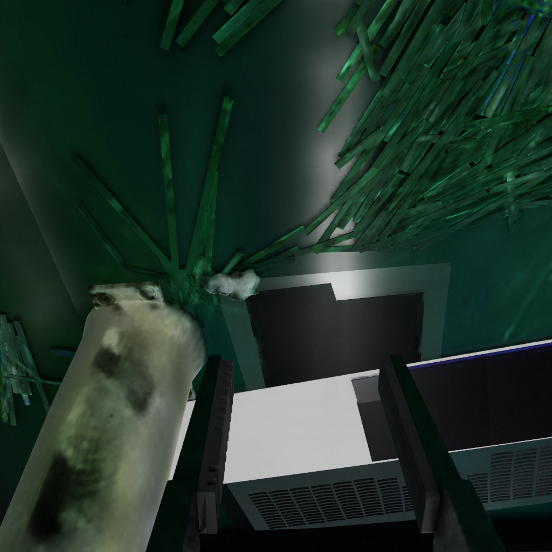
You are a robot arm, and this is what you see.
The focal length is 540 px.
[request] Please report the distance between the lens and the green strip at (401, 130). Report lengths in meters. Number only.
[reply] 0.223
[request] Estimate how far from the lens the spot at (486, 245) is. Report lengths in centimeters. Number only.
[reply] 26.8
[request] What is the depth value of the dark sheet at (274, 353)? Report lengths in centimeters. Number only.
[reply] 32.0
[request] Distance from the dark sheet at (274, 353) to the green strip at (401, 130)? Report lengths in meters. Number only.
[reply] 0.153
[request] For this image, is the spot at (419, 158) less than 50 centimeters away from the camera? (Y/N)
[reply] Y
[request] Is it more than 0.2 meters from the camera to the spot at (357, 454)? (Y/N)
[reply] Y
